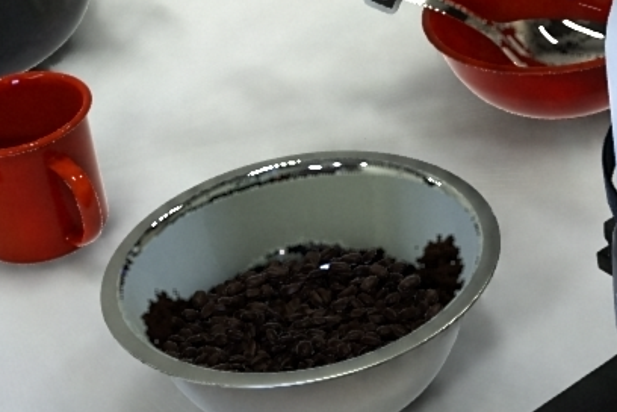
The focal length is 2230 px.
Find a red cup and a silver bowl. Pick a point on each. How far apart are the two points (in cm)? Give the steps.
Red cup: at (27, 196), depth ~ 125.8 cm
Silver bowl: at (138, 290), depth ~ 112.7 cm
Gap across the image ~ 8.0 cm
Depth gap = 125.8 - 112.7 = 13.1 cm
Total distance = sqrt(gap across the image**2 + depth gap**2) = sqrt(8.0**2 + 13.1**2) = 15.3 cm
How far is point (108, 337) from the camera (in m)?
1.208
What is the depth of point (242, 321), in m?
1.145
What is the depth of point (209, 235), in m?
1.176
